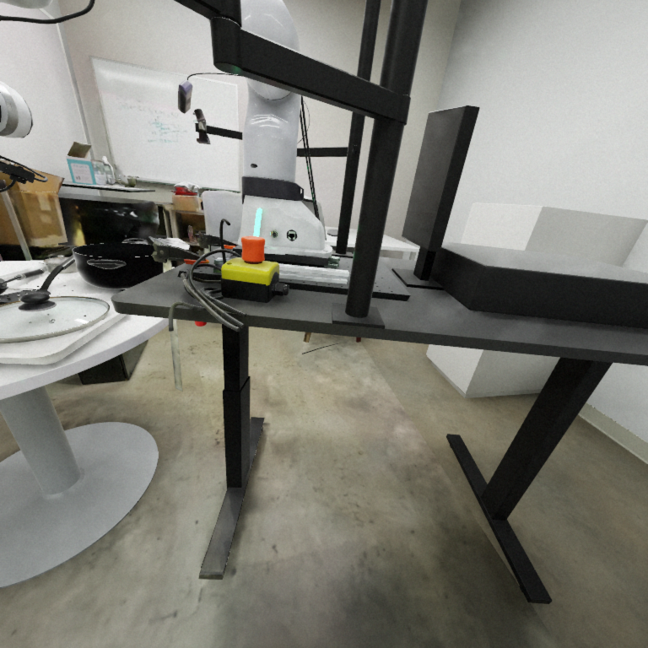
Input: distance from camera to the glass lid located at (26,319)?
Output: 0.550 m
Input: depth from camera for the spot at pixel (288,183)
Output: 0.545 m
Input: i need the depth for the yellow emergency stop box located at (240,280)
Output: 0.432 m
